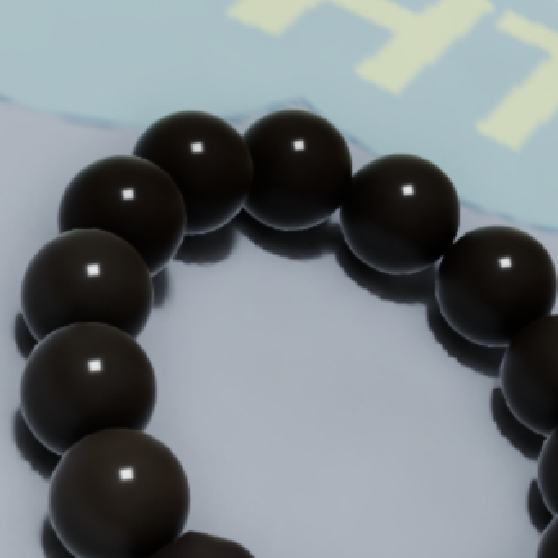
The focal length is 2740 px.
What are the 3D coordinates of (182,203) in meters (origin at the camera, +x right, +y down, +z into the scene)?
(-0.012, -0.009, 0.327)

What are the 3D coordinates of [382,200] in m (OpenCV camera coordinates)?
(0.013, -0.010, 0.345)

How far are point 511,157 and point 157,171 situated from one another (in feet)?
0.25

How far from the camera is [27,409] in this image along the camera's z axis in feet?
0.99

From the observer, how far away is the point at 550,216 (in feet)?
1.25

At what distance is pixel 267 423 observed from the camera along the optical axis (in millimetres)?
327

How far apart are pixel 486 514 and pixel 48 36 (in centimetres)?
8.6

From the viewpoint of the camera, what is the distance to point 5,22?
1.173 feet

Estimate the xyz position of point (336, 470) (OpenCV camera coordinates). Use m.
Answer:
(0.007, 0.023, 0.327)

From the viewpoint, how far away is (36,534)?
0.30 m

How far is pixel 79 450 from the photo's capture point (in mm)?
293

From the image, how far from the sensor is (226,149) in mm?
334

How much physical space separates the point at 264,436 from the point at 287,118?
43 mm

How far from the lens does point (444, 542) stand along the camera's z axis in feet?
1.07

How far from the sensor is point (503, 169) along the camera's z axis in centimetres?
38.3
